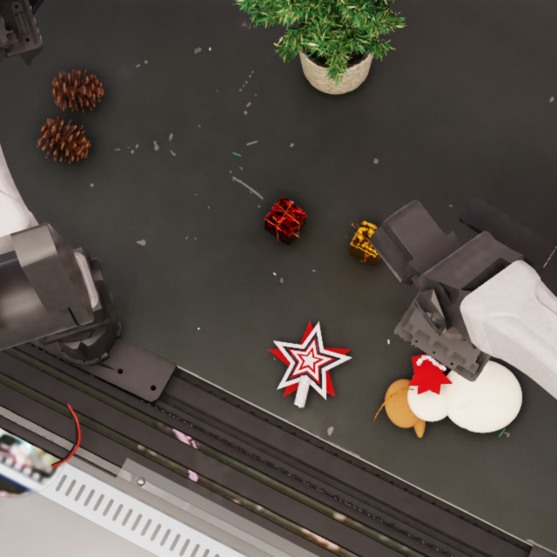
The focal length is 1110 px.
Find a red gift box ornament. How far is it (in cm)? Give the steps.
Position in the image: (280, 219)
Endpoints: (275, 237), (296, 205)
Span in the image = sqrt((296 - 275)^2 + (237 - 205)^2) = 38 px
Actual span: about 4.2 cm
Distance = focal length * actual span / span in the image = 1110 * 4.2 / 38 = 122.7 cm
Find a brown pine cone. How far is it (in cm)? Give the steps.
Position in the image: (81, 146)
Endpoints: (41, 134), (88, 147)
Span in the image = sqrt((88 - 41)^2 + (147 - 134)^2) = 49 px
Actual span: about 5.2 cm
Distance = focal length * actual span / span in the image = 1110 * 5.2 / 49 = 117.8 cm
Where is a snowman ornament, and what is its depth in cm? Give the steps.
Position in the image: (402, 406)
Endpoints: (386, 392), (521, 405)
Span in the image = sqrt((521 - 386)^2 + (405 - 392)^2) = 136 px
Actual span: about 14.0 cm
Distance = focal length * actual span / span in the image = 1110 * 14.0 / 136 = 114.3 cm
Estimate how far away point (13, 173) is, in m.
1.241
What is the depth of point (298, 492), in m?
1.131
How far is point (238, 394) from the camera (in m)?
1.161
